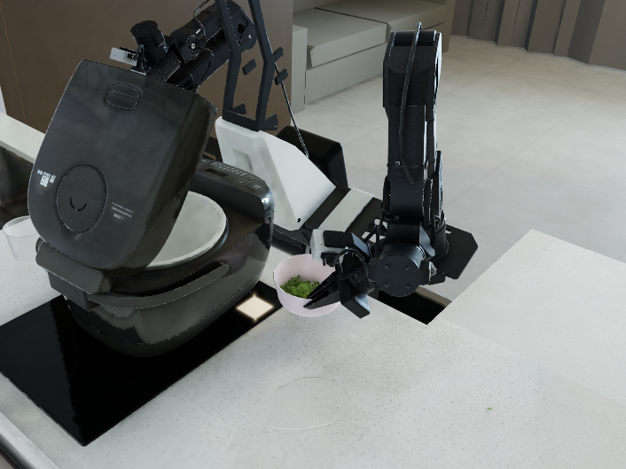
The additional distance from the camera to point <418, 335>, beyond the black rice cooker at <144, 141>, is 22.7 cm.
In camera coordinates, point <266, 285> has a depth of 114.3 cm.
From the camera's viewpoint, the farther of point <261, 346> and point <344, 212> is point <344, 212>.
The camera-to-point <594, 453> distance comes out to 85.8 cm.
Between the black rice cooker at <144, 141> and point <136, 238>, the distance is 12.7 cm.
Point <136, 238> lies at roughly 80.7 cm from the camera.
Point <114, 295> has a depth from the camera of 87.0 cm.
